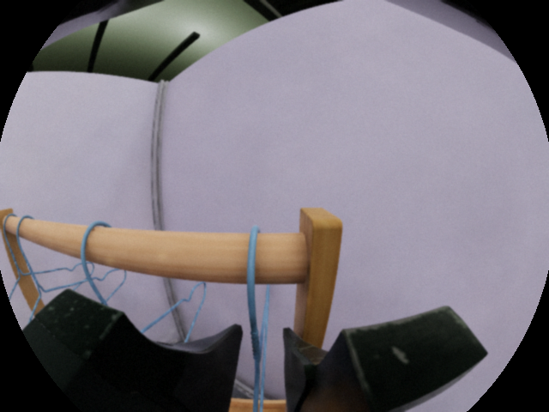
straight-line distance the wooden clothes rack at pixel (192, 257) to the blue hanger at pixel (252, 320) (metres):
0.05
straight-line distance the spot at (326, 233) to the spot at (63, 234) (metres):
0.20
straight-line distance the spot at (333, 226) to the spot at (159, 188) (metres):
0.60
